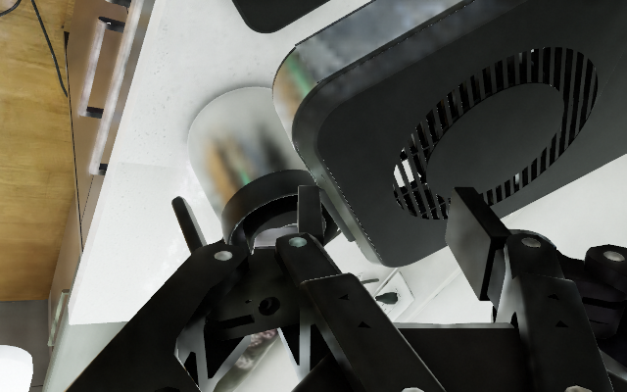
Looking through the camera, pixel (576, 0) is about 196 mm away.
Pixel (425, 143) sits 74 mm from the gripper's fingertips.
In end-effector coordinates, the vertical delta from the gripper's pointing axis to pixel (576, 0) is 66 mm up.
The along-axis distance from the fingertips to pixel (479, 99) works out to 63 mm.
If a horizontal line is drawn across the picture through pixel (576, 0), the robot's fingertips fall below it.
